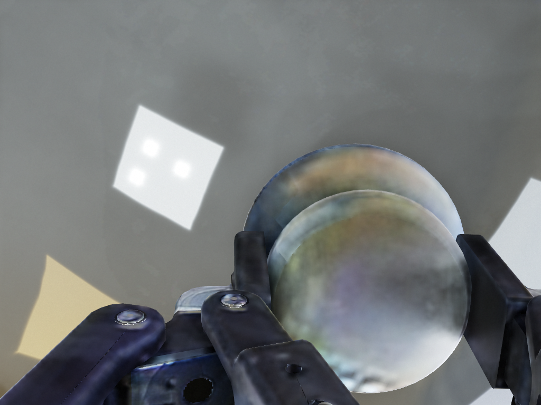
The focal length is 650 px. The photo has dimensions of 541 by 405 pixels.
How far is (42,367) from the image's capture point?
3.84 inches

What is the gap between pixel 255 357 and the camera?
0.093 meters

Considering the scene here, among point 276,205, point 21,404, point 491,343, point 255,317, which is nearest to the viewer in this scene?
point 21,404

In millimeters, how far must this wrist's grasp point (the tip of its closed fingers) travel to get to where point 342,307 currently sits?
25

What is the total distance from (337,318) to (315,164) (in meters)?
0.040

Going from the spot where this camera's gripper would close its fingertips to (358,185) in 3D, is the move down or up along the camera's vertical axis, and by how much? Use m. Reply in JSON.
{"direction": "up", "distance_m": 0.020}

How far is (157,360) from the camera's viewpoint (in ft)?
0.364

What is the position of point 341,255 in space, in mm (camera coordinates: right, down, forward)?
(16, 12, 143)

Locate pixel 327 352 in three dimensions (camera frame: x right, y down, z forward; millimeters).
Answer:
(13, 35, 151)

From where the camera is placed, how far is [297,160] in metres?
0.166

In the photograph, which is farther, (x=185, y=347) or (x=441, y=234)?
(x=441, y=234)

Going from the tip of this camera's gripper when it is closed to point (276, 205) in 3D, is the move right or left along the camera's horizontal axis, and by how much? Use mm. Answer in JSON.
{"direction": "left", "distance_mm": 21}

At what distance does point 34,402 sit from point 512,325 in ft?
0.296

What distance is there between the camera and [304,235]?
14.3 centimetres

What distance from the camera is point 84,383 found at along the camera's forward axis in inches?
3.71

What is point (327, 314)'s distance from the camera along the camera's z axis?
0.147 metres

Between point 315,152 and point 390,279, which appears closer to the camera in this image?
point 390,279

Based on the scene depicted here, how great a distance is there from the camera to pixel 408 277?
0.475 ft

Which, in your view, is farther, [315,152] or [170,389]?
[315,152]

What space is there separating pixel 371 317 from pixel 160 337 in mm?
55

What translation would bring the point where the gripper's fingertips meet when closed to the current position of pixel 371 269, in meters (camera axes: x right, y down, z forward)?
(0.000, -0.001, -0.025)

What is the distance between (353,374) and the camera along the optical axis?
153 mm

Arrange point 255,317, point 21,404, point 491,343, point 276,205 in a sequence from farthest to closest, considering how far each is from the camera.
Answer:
1. point 276,205
2. point 491,343
3. point 255,317
4. point 21,404

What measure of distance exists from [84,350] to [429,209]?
0.316 ft

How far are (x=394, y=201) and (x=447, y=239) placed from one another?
15 millimetres

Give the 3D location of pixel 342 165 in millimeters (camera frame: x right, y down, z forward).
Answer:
(18, -9, 162)

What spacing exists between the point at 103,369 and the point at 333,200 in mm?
68
